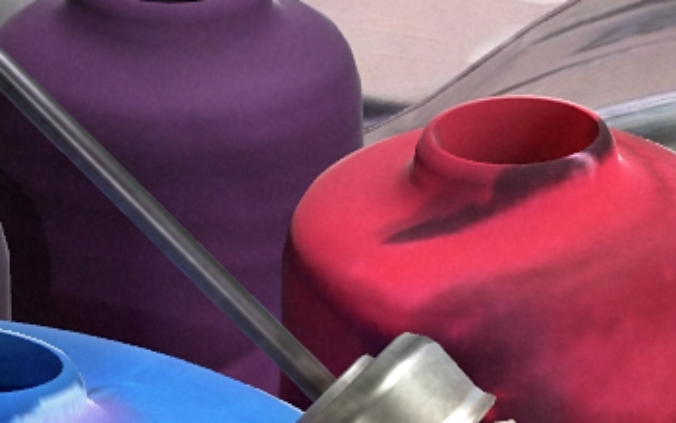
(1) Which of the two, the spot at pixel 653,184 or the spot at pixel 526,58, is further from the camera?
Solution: the spot at pixel 526,58
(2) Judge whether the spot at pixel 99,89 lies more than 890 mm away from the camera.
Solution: no
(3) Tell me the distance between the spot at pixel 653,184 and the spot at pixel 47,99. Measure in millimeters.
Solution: about 106 mm
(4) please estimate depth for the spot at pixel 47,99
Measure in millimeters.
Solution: about 359 mm
